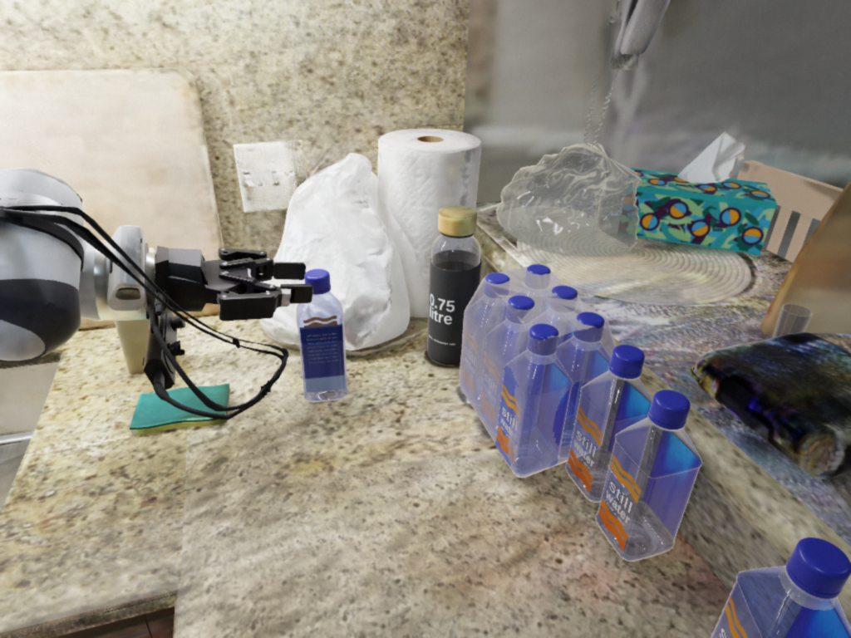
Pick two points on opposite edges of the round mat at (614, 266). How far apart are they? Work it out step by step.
True size ≈ 33.2 cm
Edges: (519, 253), (747, 286)
Size in the image = √((747 − 519)² + (286 − 253)²) = 230 px
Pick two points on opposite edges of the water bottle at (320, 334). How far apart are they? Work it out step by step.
True size ≈ 5.8 cm
Edges: (298, 337), (344, 332)
Size in the image = √((344 − 298)² + (337 − 332)²) = 46 px
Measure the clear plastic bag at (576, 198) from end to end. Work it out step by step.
True size ≈ 22.9 cm
Edges: (501, 194), (634, 202)
Size in the image = √((634 − 501)² + (202 − 194)²) = 133 px
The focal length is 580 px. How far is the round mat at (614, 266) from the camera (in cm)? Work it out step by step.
Depth = focal length × true size ÷ size in the image = 580 × 33.2 ÷ 230 = 83.7 cm
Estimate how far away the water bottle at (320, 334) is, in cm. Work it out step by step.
Depth = focal length × true size ÷ size in the image = 580 × 5.8 ÷ 46 = 73.1 cm
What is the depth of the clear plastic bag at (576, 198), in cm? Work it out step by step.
Depth = focal length × true size ÷ size in the image = 580 × 22.9 ÷ 133 = 99.9 cm
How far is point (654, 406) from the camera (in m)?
0.514
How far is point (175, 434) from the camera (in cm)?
72.5
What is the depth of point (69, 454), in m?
0.689
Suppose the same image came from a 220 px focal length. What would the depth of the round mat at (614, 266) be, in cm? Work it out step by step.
Depth = focal length × true size ÷ size in the image = 220 × 33.2 ÷ 230 = 31.8 cm
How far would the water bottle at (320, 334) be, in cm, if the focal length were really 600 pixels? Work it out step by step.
Depth = focal length × true size ÷ size in the image = 600 × 5.8 ÷ 46 = 75.7 cm
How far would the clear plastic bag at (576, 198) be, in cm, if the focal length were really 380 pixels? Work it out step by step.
Depth = focal length × true size ÷ size in the image = 380 × 22.9 ÷ 133 = 65.4 cm
